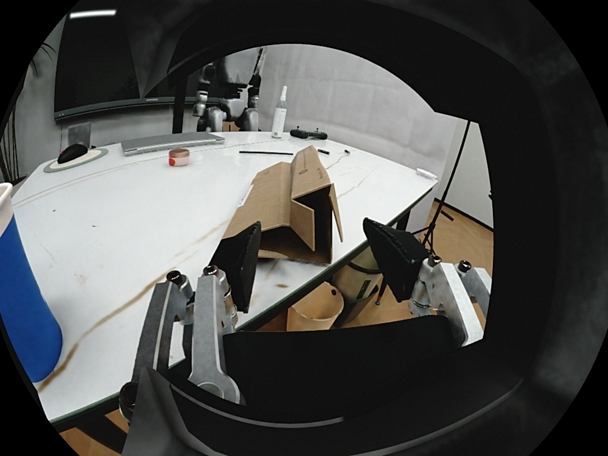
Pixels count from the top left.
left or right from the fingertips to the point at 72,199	Left.
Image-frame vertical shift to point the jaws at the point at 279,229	Down.
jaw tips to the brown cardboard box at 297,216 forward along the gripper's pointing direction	2.6 cm.
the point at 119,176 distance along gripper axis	19.9 cm.
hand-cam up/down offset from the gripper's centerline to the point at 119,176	Up 1.6 cm.
